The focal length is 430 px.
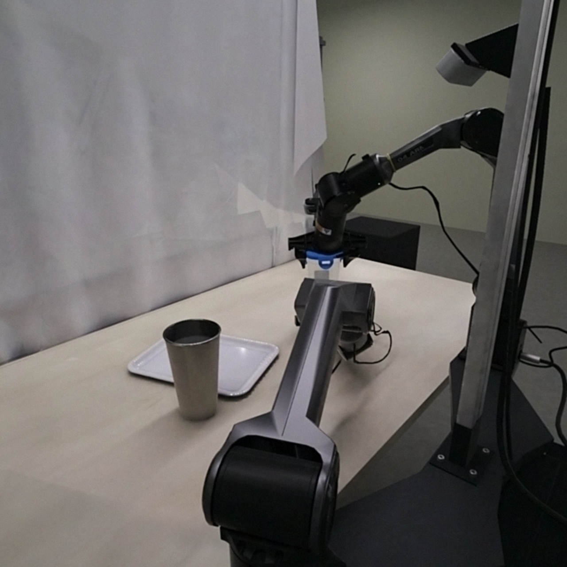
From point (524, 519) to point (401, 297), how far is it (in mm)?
723

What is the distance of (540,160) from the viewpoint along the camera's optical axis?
1.413 ft

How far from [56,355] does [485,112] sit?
903mm

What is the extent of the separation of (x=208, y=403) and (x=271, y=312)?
42.0 cm

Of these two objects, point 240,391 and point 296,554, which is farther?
point 240,391

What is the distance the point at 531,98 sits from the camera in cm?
41.0

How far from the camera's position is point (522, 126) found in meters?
0.410

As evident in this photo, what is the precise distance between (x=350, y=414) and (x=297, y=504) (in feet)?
1.373

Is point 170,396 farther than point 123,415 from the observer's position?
Yes

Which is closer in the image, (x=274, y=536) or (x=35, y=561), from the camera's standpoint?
(x=274, y=536)

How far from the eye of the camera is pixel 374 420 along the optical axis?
696 millimetres

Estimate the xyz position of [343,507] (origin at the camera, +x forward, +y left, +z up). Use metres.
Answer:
(0.487, -0.067, -0.253)

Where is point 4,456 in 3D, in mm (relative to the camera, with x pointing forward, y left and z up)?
(623, 403, -250)

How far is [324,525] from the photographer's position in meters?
0.303

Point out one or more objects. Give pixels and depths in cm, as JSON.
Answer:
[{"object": "silver metal cup", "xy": [202, 364], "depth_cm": 65.4}]

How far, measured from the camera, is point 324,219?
0.802 m

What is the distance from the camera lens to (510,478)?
0.511m

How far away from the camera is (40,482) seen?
57.9 centimetres
